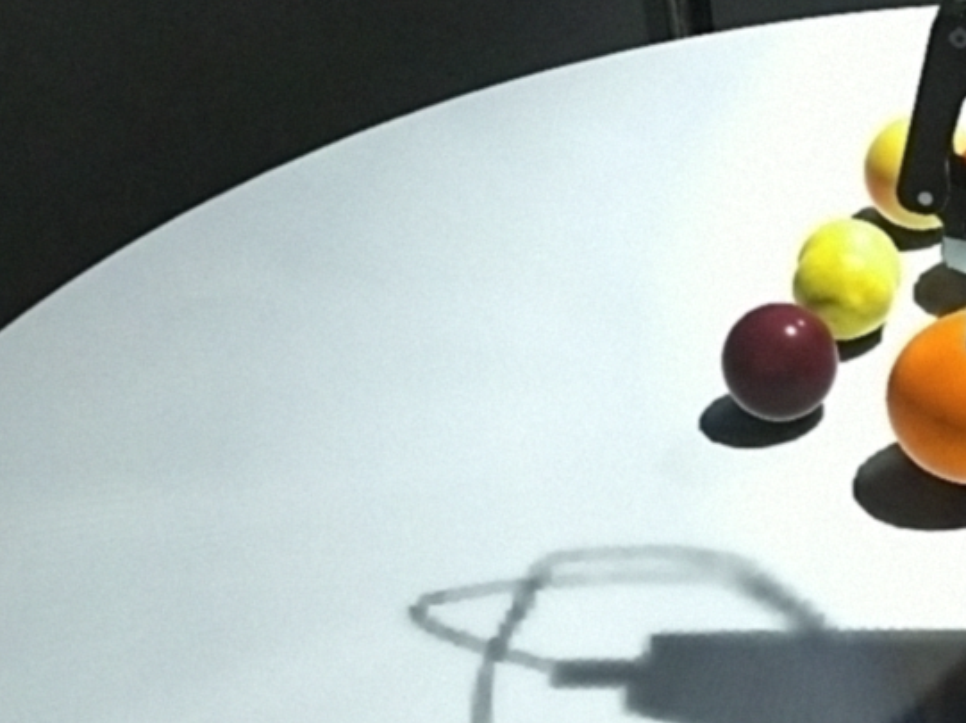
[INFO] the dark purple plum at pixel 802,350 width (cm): 5.1
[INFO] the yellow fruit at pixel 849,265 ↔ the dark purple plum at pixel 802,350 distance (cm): 6.8
